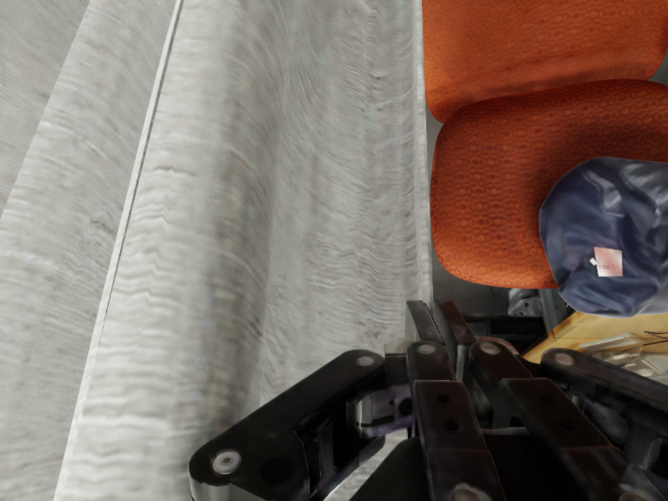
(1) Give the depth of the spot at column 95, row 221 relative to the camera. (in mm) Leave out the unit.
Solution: 231
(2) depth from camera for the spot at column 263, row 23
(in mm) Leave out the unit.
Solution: 179
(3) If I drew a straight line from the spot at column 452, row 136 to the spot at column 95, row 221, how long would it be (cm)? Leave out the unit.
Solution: 79.0
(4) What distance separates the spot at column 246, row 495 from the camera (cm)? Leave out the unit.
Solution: 7.9
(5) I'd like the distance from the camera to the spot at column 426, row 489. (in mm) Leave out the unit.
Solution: 81
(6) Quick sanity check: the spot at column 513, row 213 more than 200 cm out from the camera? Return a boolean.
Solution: False
